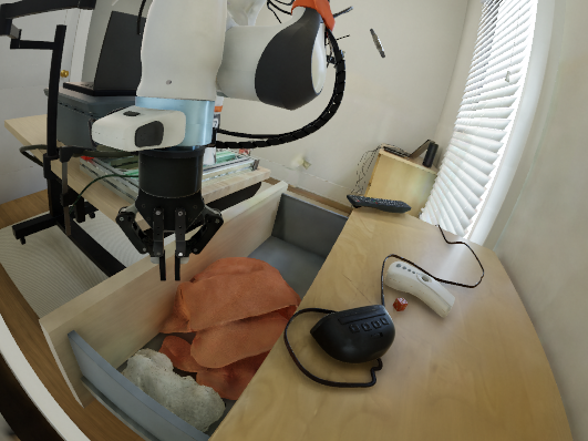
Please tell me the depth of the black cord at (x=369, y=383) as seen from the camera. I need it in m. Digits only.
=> 0.277
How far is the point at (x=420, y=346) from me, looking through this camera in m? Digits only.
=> 0.352
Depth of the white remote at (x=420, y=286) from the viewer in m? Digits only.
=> 0.437
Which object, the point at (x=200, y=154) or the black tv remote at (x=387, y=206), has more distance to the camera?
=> black tv remote at (x=387, y=206)
